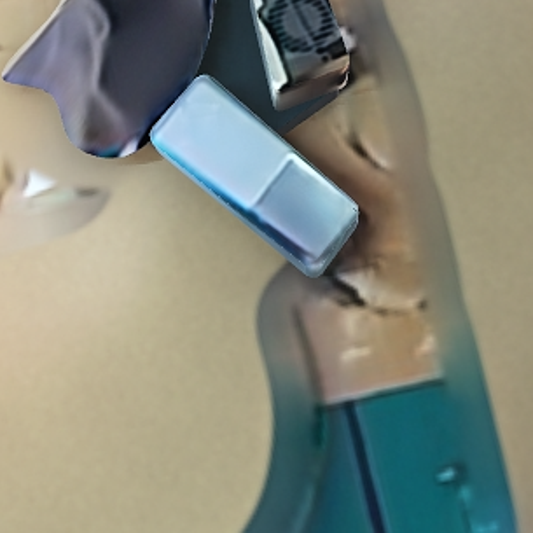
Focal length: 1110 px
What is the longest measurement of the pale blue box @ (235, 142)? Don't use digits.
one hundred twenty-nine millimetres
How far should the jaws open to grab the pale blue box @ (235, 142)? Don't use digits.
fifty-one millimetres
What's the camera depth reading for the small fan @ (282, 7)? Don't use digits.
six hundred sixty-three millimetres
